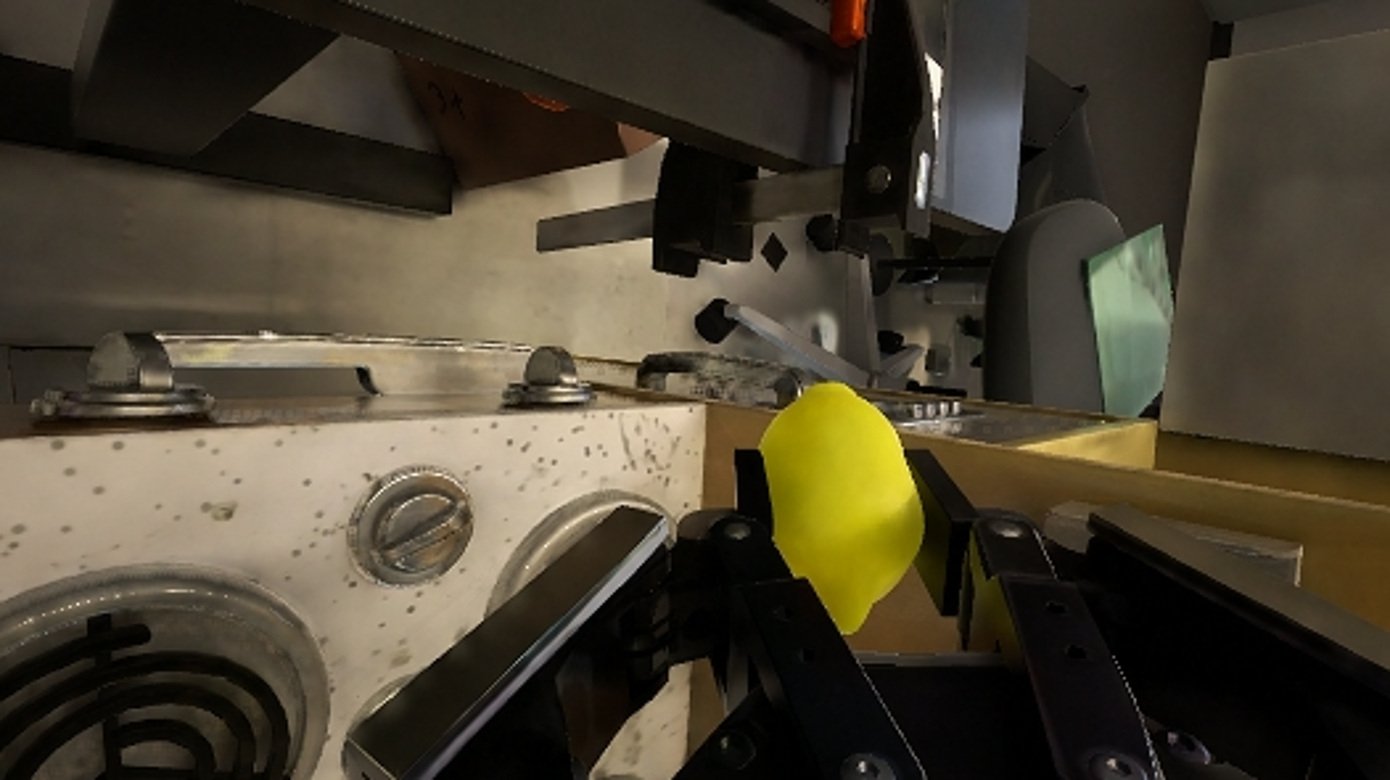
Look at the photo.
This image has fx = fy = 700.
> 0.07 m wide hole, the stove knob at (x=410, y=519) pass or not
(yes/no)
Yes.
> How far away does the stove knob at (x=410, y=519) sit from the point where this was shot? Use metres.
Around 0.296 m.
